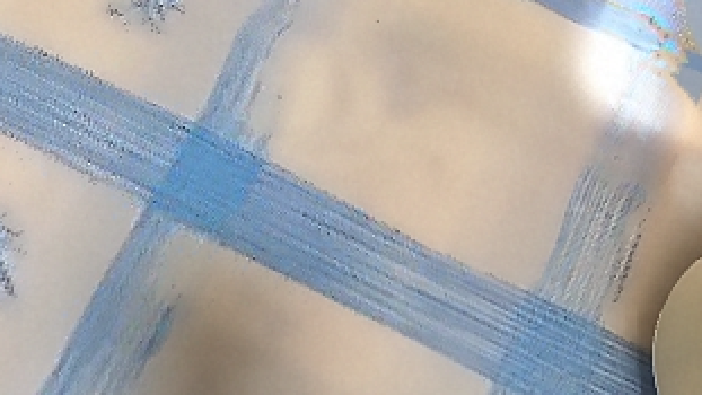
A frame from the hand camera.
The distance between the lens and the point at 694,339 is 19.7 centimetres.
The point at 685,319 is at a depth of 20.3 centimetres.
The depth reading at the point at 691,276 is 21.4 centimetres.
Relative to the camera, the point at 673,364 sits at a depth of 20.3 centimetres.
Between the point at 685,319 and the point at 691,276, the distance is 1.5 centimetres.
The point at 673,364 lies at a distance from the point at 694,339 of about 1.0 centimetres.
